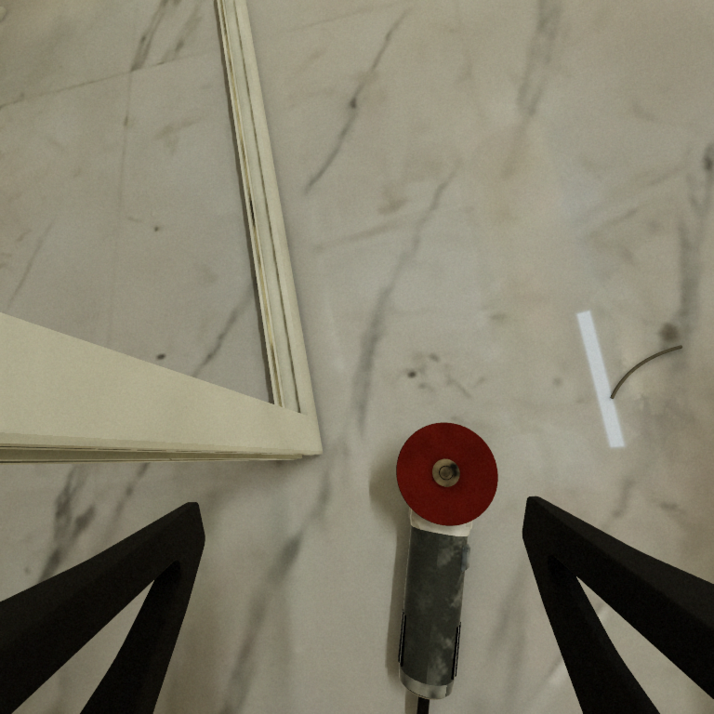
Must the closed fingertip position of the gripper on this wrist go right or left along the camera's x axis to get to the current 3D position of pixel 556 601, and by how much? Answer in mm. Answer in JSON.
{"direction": "right", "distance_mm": 45}

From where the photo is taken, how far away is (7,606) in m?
0.062

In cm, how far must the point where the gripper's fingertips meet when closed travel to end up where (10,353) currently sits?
13.3

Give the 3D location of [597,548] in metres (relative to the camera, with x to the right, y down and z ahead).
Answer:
(0.046, 0.037, 0.077)

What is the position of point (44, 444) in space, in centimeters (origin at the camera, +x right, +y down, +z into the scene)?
(-11.4, 3.2, 14.6)

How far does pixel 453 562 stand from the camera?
0.409 metres

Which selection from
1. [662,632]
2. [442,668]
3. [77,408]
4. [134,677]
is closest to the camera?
[662,632]

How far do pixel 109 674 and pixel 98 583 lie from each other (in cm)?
3.1

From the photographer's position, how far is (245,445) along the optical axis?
0.990 ft

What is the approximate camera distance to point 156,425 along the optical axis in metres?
0.207

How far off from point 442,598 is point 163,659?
0.377 metres

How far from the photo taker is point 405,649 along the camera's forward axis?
406 millimetres

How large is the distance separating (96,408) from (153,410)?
0.123 feet

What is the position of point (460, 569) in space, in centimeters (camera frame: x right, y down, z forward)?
(10.7, 21.9, 41.3)

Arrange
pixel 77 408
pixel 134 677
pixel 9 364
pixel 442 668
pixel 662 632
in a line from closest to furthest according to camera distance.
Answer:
pixel 662 632 → pixel 134 677 → pixel 9 364 → pixel 77 408 → pixel 442 668

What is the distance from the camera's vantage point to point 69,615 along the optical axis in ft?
0.209

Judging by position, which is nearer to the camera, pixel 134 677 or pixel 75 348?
pixel 134 677

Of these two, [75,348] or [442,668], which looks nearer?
[75,348]

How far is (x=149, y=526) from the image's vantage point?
9.2 centimetres

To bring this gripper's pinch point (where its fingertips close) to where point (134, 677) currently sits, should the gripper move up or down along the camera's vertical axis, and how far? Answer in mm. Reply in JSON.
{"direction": "down", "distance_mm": 22}

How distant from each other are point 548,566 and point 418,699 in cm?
42.9

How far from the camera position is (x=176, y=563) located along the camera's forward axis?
98mm

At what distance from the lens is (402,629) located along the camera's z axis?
1.376 ft

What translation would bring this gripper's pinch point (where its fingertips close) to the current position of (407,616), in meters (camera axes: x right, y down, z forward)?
(0.051, 0.223, 0.301)

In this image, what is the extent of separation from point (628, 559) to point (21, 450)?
20.9 centimetres
